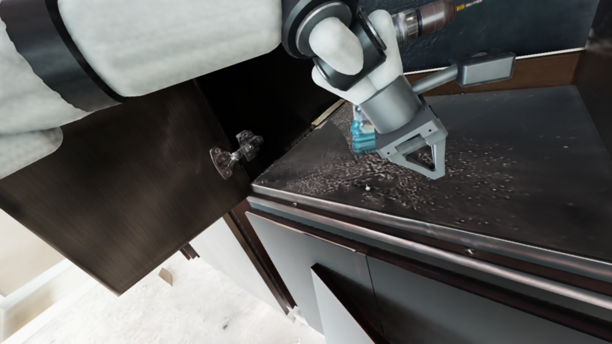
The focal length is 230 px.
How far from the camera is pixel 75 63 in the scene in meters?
0.123

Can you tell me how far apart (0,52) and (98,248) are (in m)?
0.303

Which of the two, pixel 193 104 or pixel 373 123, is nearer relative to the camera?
pixel 373 123

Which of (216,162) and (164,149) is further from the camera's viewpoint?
(216,162)

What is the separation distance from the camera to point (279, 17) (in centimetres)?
15.9

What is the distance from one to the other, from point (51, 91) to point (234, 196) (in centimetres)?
34.4

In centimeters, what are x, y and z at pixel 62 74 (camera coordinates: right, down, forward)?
(-13.1, -5.2, 12.4)

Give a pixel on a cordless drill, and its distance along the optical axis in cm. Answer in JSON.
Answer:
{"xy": [438, 13], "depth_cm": 32.0}

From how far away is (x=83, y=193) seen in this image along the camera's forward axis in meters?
0.300

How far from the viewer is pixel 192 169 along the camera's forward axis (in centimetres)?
39.1

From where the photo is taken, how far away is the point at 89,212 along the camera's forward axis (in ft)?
1.008

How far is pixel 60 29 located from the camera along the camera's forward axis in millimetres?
118

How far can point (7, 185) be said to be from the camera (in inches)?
10.02

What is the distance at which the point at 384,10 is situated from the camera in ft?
0.644

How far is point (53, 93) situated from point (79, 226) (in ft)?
0.864

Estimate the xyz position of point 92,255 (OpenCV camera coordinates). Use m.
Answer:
(-0.296, 0.116, 0.319)

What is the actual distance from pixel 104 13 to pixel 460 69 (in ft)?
0.909

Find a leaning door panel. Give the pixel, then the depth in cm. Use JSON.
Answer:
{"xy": [337, 328], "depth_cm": 43.0}

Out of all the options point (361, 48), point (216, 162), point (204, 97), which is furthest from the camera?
point (216, 162)
